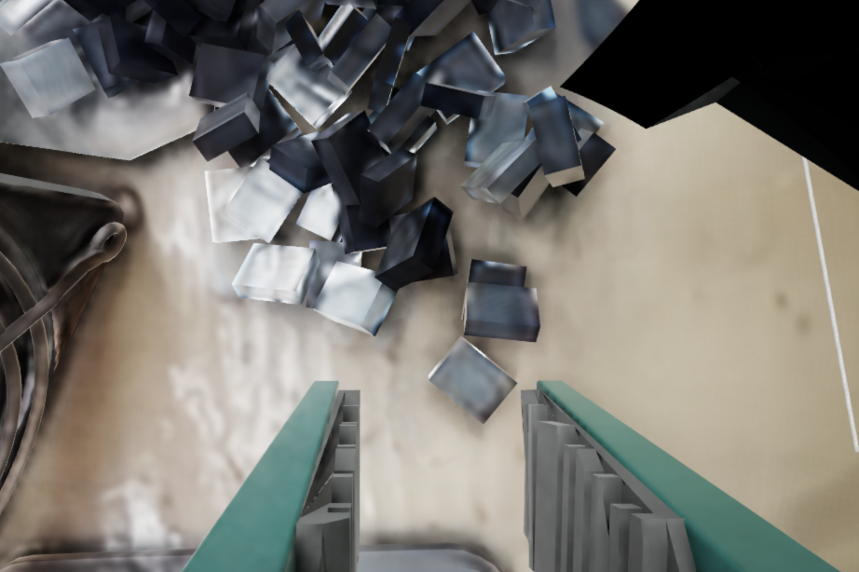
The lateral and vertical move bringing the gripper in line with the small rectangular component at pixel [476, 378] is 0.9 cm to the right and 0.8 cm up.
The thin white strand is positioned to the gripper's right.
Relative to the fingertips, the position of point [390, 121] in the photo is higher.
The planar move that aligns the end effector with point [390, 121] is 0.7 cm to the left and 5.4 cm up.
